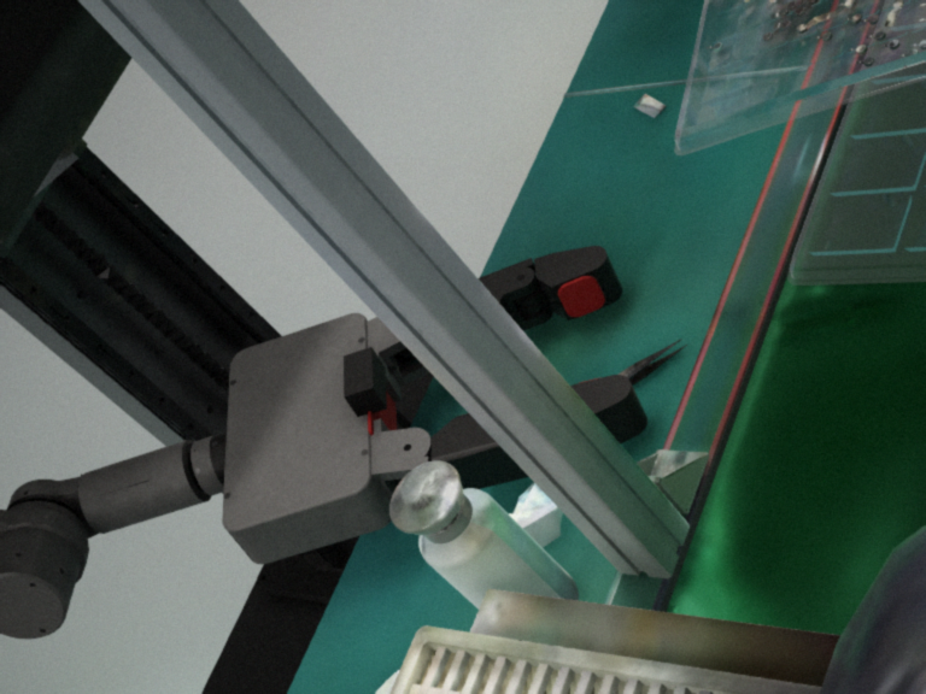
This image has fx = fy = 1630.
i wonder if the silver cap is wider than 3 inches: no
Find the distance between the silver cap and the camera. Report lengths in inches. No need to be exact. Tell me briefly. The depth at the silver cap is 38 inches.
